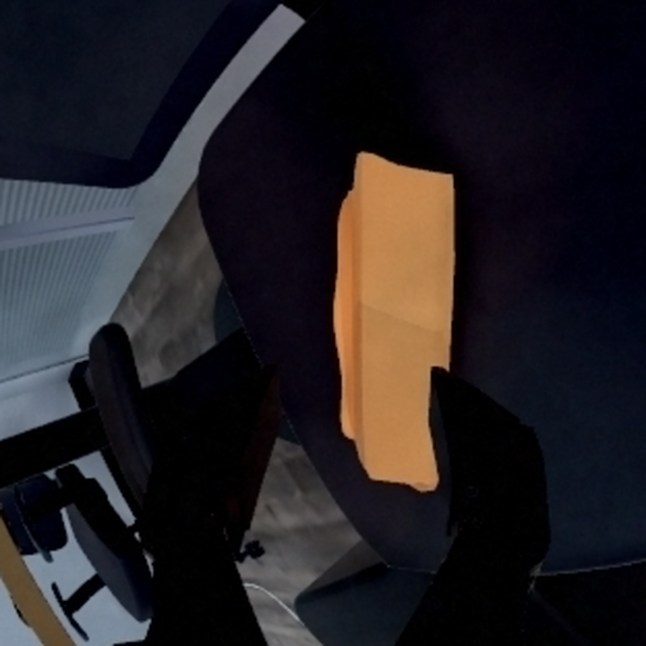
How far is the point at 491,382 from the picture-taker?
0.291 meters

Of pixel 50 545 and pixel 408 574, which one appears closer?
pixel 408 574

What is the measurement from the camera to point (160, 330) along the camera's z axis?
151.1 centimetres

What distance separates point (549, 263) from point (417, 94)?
130mm

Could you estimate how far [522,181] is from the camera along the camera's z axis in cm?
23.8

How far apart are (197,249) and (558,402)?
111.7 centimetres

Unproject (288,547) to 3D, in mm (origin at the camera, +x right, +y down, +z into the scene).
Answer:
(-119, 701, 1390)

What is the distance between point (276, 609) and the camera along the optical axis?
5.335 ft

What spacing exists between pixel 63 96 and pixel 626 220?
37.4 centimetres

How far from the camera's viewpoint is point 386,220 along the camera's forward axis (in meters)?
0.264

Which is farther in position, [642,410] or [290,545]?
[290,545]

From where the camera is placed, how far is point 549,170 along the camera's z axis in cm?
22.6

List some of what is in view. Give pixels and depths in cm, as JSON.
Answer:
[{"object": "orange cloth", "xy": [377, 326], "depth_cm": 28.7}]

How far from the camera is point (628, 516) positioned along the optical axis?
258 mm

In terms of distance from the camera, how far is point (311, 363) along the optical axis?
392 mm

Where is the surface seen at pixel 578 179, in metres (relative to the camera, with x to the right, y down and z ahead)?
(0.134, -0.073, 0.217)

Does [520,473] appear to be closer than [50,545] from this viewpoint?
Yes

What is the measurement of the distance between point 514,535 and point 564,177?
192mm
